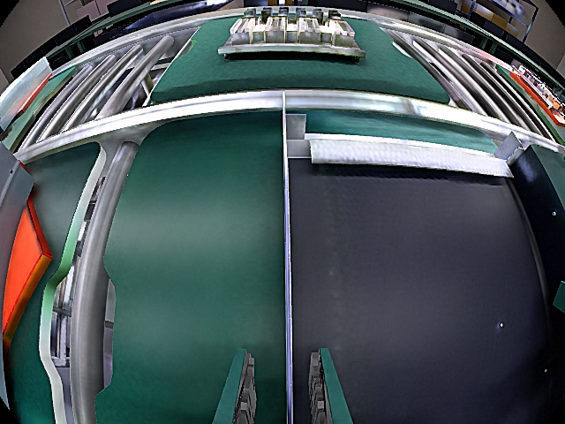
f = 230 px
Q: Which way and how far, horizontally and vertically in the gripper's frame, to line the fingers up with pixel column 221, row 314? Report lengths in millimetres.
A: left 42 mm and down 11 mm
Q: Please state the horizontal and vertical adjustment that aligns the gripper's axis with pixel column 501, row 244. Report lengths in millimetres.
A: right 201 mm and up 29 mm
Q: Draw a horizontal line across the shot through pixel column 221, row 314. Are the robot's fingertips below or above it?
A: below
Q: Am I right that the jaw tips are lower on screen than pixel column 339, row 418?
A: no
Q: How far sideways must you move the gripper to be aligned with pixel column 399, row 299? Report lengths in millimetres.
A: right 76 mm
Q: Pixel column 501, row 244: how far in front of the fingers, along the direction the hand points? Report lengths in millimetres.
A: 63 mm
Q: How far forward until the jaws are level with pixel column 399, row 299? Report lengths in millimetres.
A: 44 mm
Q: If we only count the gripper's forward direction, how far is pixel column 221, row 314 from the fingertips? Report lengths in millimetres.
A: 56 mm
